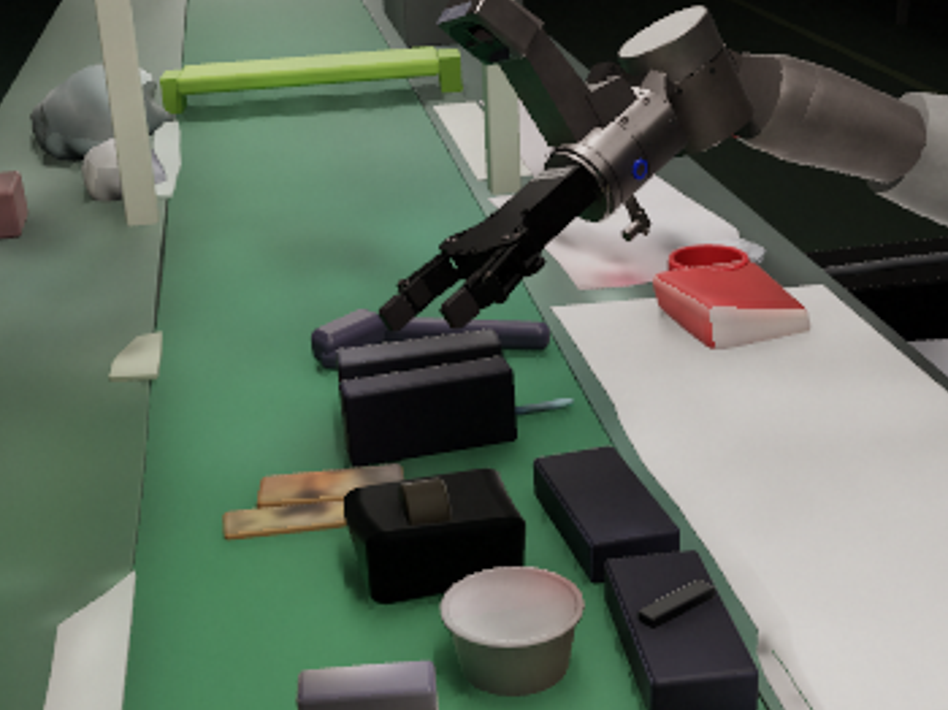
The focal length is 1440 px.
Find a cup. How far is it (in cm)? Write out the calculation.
Position in the image: (507, 611)
Edges: (449, 631), (573, 631)
Size in pixels = 573 - 449 = 124 px
Physical size ≈ 7.2 cm
Distance = focal length * physical size / size in pixels = 1440 * 7.2 / 124 = 83.6 cm
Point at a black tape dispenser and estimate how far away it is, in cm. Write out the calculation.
Position in the image: (396, 559)
Edges: (355, 548), (524, 520)
Size in pixels = sqrt((524 - 355)^2 + (548 - 520)^2) = 171 px
Physical size ≈ 11.3 cm
Distance = focal length * physical size / size in pixels = 1440 * 11.3 / 171 = 95.2 cm
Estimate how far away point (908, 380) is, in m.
1.207
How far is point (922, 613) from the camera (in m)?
0.897
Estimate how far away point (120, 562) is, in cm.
102.0
